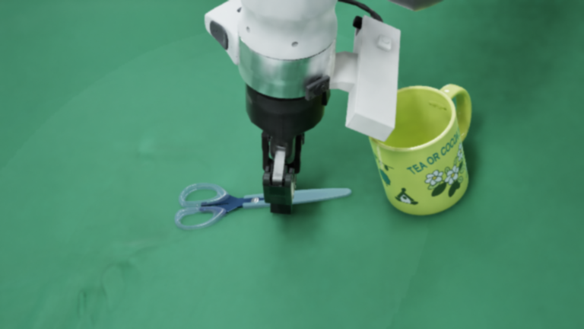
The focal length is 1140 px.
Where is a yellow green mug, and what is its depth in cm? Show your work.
Position in the image: (426, 165)
Edge pixels: (419, 86), (419, 215)
Span in pixels = 215 - 86 = 129 px
Actual span ≈ 12.5 cm
Distance = focal length × actual span / span in pixels = 1140 × 12.5 / 129 = 110.5 cm
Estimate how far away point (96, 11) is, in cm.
149.3
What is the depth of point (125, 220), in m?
1.21
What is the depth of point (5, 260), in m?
1.22
